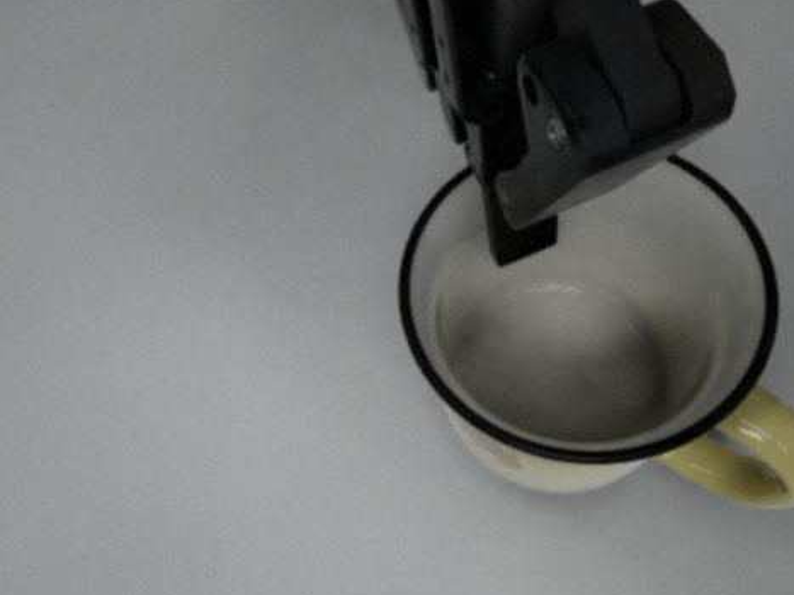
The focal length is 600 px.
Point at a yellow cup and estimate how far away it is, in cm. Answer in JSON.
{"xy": [614, 395], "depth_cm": 22.0}
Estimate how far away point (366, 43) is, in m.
0.320
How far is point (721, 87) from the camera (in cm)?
9.2
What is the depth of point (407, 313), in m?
0.158
